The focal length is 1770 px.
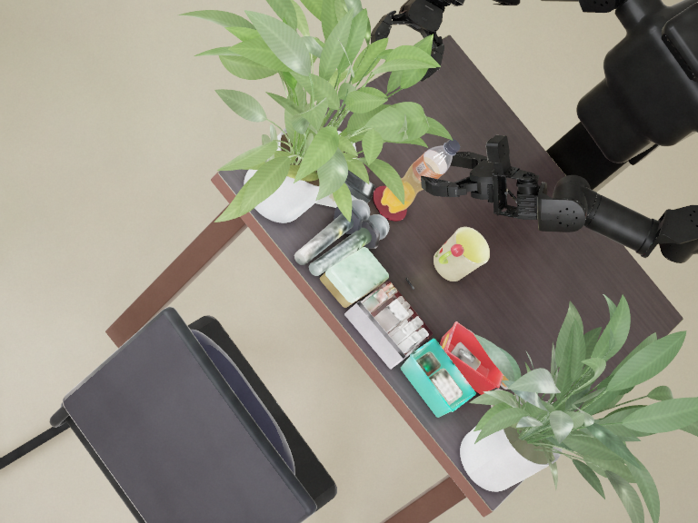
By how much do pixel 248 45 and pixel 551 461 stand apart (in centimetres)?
102.8

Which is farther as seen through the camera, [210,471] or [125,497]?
[125,497]

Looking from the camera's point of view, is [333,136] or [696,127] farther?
[696,127]

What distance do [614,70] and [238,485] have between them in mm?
1375

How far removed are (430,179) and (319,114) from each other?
19.43 inches

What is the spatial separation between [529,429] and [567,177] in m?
0.542

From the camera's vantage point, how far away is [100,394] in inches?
131.92

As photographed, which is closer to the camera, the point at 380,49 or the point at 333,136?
the point at 333,136

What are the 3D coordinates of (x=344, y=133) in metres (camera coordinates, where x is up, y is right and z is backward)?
(0.260, -0.010, -3.592)

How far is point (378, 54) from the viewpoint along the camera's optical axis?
11.321 feet

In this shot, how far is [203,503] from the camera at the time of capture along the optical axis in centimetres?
328.5

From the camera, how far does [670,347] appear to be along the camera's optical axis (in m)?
3.398

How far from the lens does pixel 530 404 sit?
3507 millimetres

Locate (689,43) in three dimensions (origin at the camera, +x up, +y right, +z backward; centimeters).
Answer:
(46.2, 71.9, -374.8)

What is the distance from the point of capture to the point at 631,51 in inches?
153.98

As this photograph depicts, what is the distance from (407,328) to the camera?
365.5 cm

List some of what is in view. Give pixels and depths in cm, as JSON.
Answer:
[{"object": "potted plant", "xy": [531, 421], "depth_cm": 341.2}, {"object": "pale yellow cup", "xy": [472, 243], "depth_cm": 391.6}, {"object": "pale green rectangular block", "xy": [346, 272], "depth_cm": 368.6}]

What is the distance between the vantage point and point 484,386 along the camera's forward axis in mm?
3754
